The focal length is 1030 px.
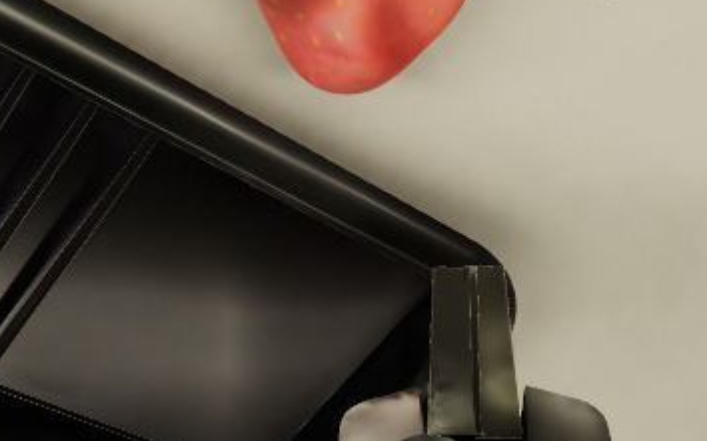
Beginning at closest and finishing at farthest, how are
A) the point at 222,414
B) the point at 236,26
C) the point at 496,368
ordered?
the point at 496,368 → the point at 236,26 → the point at 222,414

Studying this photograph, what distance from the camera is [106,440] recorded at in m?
0.348

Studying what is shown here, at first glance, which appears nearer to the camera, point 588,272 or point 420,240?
point 420,240

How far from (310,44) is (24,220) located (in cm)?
11.1

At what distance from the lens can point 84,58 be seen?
0.788 ft

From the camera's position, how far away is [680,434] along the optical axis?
1.247ft

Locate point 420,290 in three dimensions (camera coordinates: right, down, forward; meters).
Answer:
(0.021, 0.022, 0.326)

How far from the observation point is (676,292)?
337mm

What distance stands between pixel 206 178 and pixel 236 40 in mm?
43

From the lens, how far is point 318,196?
0.266 meters

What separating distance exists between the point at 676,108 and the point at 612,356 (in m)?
0.099

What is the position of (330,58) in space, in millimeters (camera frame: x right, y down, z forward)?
(-5, -36, 235)

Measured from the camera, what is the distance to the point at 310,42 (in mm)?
234

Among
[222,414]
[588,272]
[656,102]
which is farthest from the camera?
[222,414]

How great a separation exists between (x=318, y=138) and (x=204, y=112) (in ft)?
0.158

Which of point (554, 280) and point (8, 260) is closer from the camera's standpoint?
point (8, 260)

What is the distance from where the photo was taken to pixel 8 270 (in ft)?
1.012

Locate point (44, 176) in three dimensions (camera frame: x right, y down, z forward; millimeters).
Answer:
(-83, -12, 289)

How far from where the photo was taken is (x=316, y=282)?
32.0cm

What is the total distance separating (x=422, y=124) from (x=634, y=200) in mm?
74

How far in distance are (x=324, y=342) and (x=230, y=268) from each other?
0.043 m

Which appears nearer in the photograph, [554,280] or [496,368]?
[496,368]

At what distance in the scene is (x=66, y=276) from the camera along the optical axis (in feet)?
1.022
